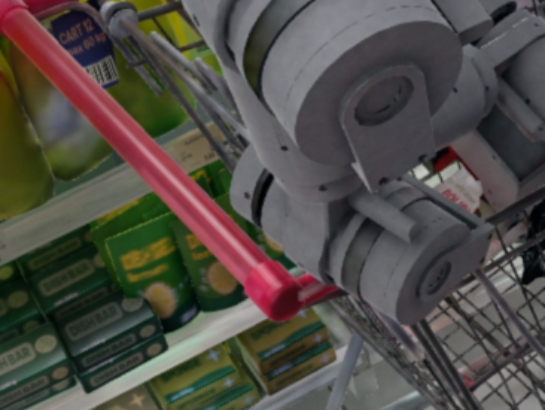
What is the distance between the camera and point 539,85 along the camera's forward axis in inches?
47.43

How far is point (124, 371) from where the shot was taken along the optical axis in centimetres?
182.1

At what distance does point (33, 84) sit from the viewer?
5.152 ft

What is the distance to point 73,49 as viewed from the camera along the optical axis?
149.3 cm

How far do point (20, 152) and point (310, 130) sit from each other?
930 mm

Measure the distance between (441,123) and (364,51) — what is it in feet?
1.51

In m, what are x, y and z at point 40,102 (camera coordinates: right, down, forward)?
(-0.224, -0.099, 1.586)

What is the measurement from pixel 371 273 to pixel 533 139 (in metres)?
0.29

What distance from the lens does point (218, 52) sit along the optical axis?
2.412ft

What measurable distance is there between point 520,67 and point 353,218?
0.912 feet

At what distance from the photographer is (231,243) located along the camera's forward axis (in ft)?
3.80

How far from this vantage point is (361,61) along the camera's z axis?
0.68 m

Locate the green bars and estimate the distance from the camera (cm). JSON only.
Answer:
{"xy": [30, 373], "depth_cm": 177.2}

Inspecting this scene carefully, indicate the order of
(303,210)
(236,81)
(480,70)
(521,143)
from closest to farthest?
(236,81) → (303,210) → (480,70) → (521,143)

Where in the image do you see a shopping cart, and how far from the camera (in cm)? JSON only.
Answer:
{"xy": [280, 297], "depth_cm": 111.6}

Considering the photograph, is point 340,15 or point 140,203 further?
point 140,203

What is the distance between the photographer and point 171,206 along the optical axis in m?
1.21

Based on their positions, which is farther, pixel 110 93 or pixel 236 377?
pixel 236 377

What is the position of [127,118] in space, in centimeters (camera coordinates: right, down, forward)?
(-11.3, -6.7, 127.3)
